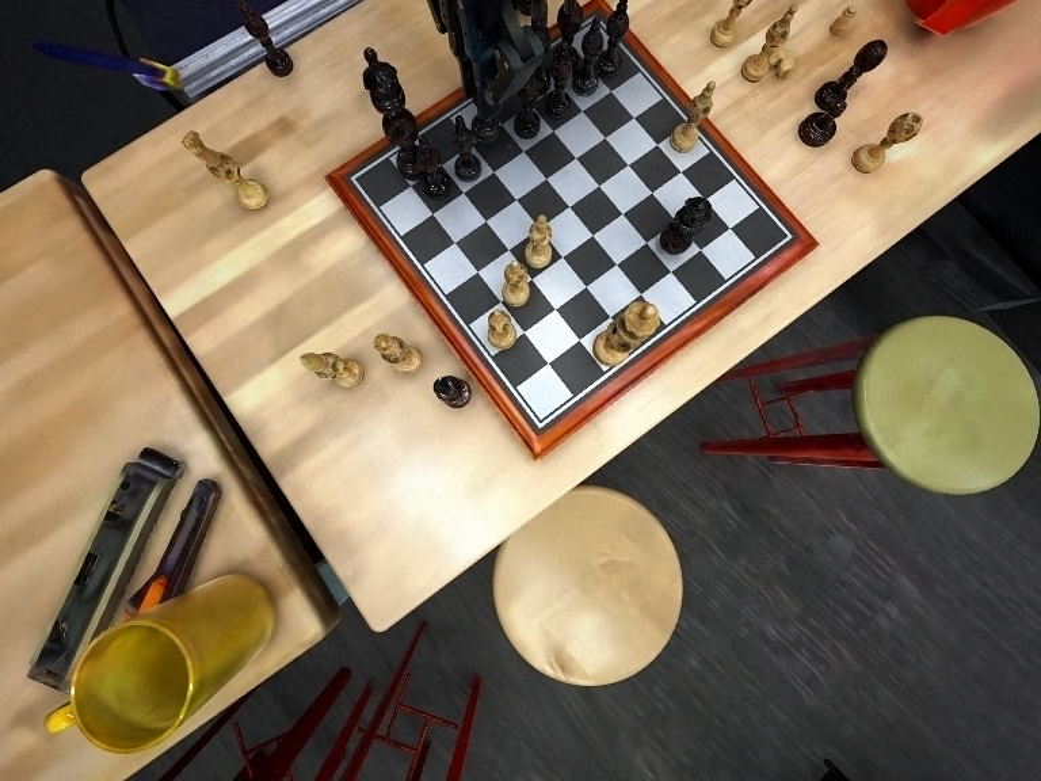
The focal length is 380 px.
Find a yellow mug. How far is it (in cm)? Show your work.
Pixel: (119, 707)
Opposite edges: (121, 622), (200, 708)
Apparent span = √((200 − 121)² + (708 − 622)²) = 117 px
Actual span ≈ 8.5 cm
Distance = focal length × actual span / apparent span = 380 × 8.5 / 117 = 27.6 cm
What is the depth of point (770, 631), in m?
1.300
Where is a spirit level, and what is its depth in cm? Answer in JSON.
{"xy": [117, 549], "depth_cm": 36.1}
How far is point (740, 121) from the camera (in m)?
0.433
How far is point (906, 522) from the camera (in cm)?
134.3
